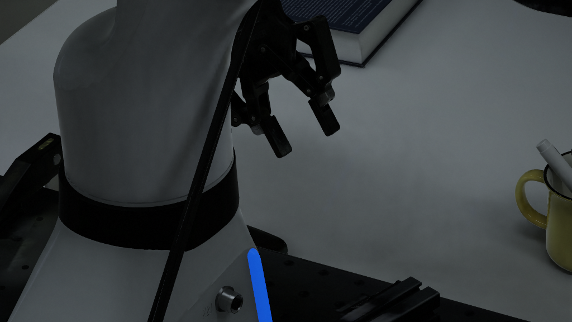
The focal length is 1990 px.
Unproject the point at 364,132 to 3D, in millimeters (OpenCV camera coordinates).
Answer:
(83, -30, 2093)

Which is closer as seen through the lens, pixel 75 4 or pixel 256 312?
pixel 256 312

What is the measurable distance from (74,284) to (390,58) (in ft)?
3.338

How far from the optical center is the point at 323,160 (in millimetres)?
2051

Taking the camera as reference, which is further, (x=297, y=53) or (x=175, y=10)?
(x=297, y=53)

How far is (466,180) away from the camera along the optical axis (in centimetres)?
200.4

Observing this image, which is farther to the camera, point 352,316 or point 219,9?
point 352,316

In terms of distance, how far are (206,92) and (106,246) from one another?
0.121 metres

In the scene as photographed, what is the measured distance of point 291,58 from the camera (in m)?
1.822

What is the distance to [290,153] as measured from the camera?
206.5cm

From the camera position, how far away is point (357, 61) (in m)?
2.210

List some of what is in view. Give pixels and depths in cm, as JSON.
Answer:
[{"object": "white marker", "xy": [563, 175], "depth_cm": 184.7}]

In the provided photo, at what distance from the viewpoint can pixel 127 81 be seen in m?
1.198

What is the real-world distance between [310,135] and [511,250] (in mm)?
296

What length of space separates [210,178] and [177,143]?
4.1cm

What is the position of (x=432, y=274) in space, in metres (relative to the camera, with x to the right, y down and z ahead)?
(0.138, 0.106, 1.869)

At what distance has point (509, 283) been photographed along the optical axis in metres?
1.850

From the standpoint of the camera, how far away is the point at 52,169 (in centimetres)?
159.6
